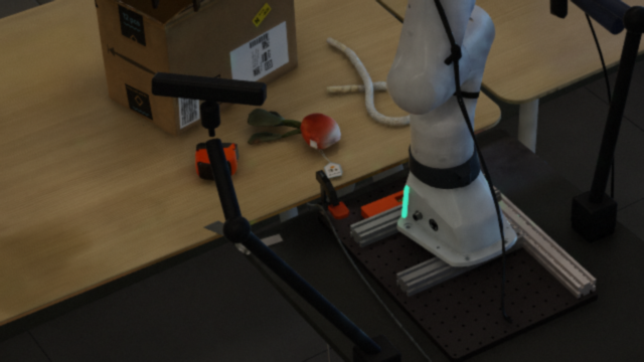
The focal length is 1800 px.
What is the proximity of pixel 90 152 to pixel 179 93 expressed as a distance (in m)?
0.835

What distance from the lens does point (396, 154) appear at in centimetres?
348.0

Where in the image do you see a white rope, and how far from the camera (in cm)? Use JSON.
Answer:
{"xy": [374, 114], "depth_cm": 356.1}

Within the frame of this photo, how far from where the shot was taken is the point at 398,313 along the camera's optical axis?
10.132ft

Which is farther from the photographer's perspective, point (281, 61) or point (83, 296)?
point (83, 296)

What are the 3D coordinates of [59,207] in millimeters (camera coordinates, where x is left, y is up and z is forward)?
(493, -50, 3395)

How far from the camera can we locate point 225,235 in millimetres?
2749

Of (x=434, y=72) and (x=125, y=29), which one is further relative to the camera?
(x=125, y=29)

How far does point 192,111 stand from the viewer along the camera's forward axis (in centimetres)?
354.6

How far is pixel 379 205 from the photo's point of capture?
327.0cm

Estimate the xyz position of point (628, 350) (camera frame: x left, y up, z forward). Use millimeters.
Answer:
(-509, -282, 2994)

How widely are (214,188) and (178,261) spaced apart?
56.55 inches

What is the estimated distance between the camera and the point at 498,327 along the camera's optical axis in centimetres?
303.2

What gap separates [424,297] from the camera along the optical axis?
10.165ft

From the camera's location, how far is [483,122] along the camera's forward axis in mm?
3549

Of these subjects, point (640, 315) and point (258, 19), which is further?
point (258, 19)

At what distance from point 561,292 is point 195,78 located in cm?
78.4

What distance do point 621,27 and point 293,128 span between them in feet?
2.530
